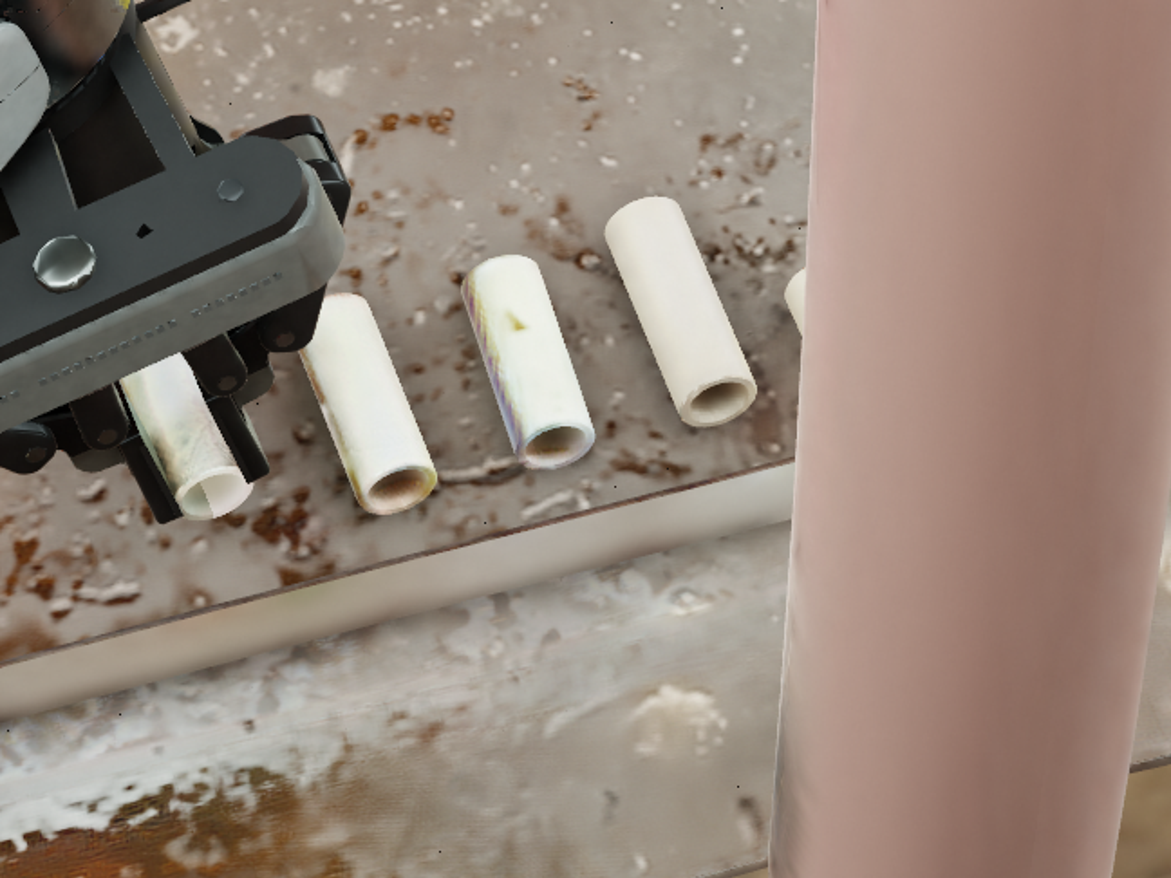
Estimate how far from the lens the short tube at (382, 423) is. 5.5 feet
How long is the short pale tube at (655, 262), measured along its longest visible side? 0.2 feet
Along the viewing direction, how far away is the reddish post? 5.0 feet
